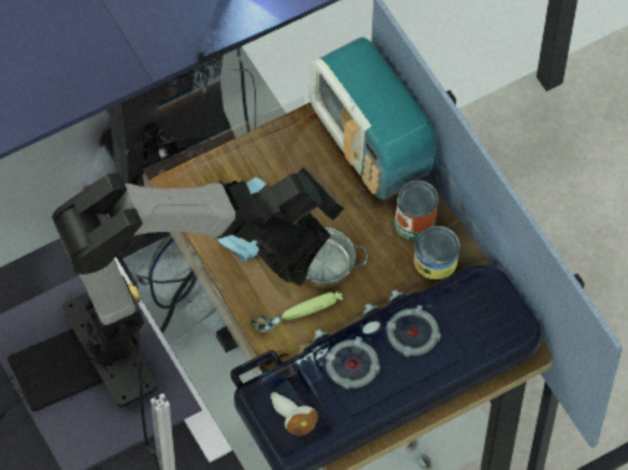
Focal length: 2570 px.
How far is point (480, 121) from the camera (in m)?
5.017
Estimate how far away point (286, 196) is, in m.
3.790
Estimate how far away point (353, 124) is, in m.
4.065
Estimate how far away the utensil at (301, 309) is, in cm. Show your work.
True span ≈ 15.0 cm
Endpoints: (251, 326), (342, 297)
Apparent span = √((342 - 251)² + (326 - 297)²) = 96 px
Depth = focal length · true span / apparent span = 2570 · 15.0 / 96 = 401.6 cm
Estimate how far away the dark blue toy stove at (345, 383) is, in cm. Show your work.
True span ≈ 47.9 cm
Endpoints: (250, 431), (521, 296)
Apparent span = √((521 - 250)² + (431 - 296)²) = 303 px
Depth = focal length · true span / apparent span = 2570 · 47.9 / 303 = 406.3 cm
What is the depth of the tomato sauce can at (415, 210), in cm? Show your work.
True span ≈ 10.0 cm
Endpoints: (412, 240), (420, 180)
Apparent span = √((420 - 412)² + (240 - 180)²) = 61 px
Depth = focal length · true span / apparent span = 2570 · 10.0 / 61 = 421.3 cm
